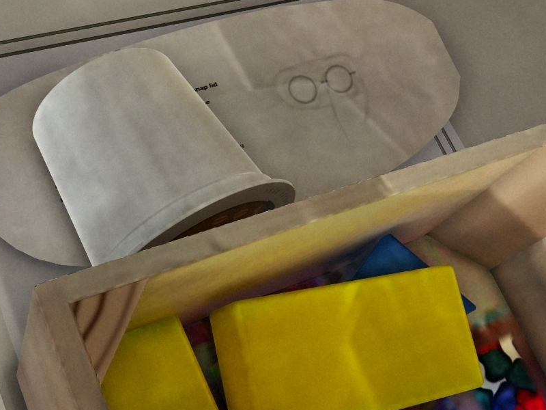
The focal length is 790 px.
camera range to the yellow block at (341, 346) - 0.172 meters.
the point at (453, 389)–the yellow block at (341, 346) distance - 0.030 meters.
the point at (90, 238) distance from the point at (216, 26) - 0.085 meters.
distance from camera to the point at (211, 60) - 0.219 meters.
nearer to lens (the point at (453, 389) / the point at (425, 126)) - The point at (453, 389).
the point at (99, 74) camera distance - 0.168 meters.
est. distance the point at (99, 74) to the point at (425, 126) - 0.107 meters.
